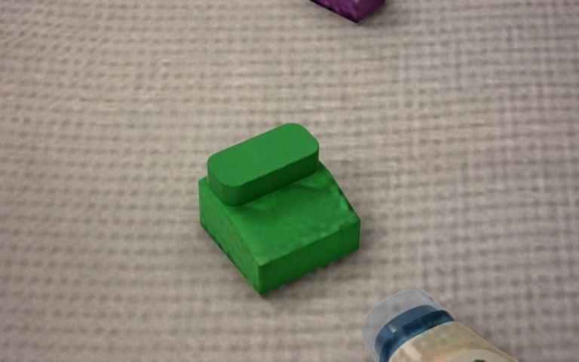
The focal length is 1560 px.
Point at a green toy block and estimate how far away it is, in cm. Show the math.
Location: (280, 202)
Edges: (242, 141), (304, 274)
Size in the image = √((304 − 242)² + (274 − 141)²) = 147 px
Physical size ≈ 8.0 cm
Distance from the camera = focal length × physical size / size in the image = 1560 × 8.0 / 147 = 84.9 cm
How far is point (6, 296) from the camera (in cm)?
83.8
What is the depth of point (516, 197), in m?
0.896
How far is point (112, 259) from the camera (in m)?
0.858
